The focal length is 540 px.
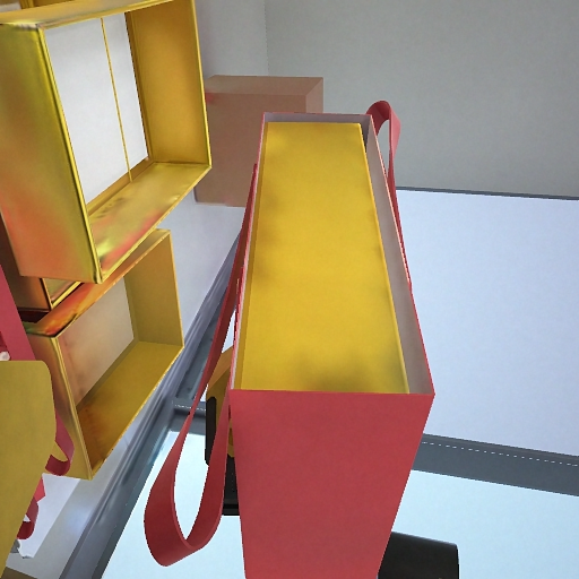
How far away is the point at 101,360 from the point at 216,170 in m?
1.419

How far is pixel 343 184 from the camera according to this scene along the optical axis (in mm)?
231

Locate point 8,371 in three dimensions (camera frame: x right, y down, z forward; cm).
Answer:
(-3.9, 1.1, 7.5)

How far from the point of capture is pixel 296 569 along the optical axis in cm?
22.0

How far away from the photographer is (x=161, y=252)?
485mm

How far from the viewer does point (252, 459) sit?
0.165m

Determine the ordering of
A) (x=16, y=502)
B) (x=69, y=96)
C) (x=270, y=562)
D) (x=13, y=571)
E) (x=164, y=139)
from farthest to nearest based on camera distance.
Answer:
(x=13, y=571), (x=164, y=139), (x=69, y=96), (x=270, y=562), (x=16, y=502)

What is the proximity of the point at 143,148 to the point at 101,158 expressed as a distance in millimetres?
59

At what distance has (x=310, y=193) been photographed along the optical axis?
22.5 cm

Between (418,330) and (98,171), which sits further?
(98,171)

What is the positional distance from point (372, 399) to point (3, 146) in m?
0.212

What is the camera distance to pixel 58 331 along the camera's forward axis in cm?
33.1

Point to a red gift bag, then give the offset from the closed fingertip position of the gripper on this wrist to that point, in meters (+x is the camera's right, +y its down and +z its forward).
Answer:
(314, 477), offset (0.001, 0.043, 0.082)

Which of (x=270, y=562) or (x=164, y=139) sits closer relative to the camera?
(x=270, y=562)

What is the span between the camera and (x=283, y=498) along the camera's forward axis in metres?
0.181

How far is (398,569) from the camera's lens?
13.30 inches

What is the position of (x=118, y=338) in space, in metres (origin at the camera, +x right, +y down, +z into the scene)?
(-0.157, 0.045, 0.496)

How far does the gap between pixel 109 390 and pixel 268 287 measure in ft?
1.102
